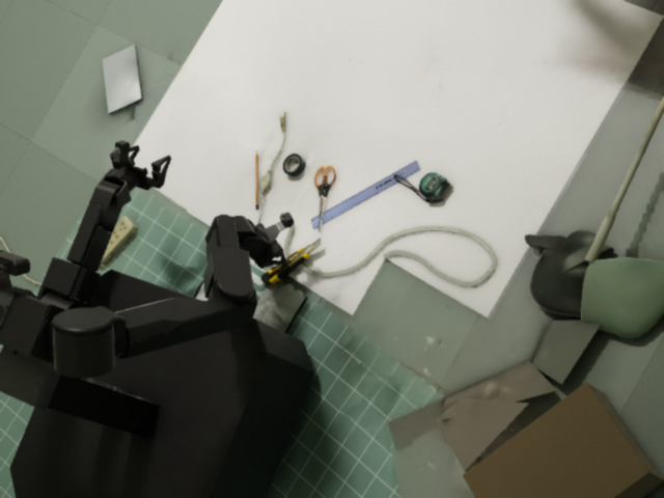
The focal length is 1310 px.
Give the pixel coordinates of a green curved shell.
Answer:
[640, 293]

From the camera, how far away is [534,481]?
2659mm

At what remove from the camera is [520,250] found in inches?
116.36

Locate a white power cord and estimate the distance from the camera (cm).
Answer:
(268, 180), 337.3 cm

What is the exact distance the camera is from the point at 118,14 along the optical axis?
3.884 meters

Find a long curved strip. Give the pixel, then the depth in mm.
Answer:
(414,257), 3086 mm

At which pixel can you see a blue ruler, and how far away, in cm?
[390, 178], 319.4 cm

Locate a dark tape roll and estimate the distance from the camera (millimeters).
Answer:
(294, 173), 3330 millimeters

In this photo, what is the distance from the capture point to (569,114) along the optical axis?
2.999 meters

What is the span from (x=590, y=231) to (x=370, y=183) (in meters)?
0.607

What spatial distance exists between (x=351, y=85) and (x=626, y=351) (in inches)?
40.87

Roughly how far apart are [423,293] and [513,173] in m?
0.345

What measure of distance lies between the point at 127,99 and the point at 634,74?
4.902 ft

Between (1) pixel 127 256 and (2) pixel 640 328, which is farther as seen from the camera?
(1) pixel 127 256

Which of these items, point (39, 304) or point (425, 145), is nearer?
point (39, 304)

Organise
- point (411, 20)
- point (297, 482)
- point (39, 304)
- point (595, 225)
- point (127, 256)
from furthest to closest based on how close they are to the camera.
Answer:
point (127, 256)
point (411, 20)
point (297, 482)
point (595, 225)
point (39, 304)

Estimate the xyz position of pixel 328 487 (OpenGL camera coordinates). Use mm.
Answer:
(-8, -550, -3024)

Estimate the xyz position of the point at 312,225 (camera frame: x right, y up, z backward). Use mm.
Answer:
(-48, 58, -3271)

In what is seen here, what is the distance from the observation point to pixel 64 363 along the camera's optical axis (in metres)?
2.575

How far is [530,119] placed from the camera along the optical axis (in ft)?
9.996

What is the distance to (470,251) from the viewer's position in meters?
3.020

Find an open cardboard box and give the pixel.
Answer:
(592, 445)

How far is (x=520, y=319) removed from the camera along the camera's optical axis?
2.906 m
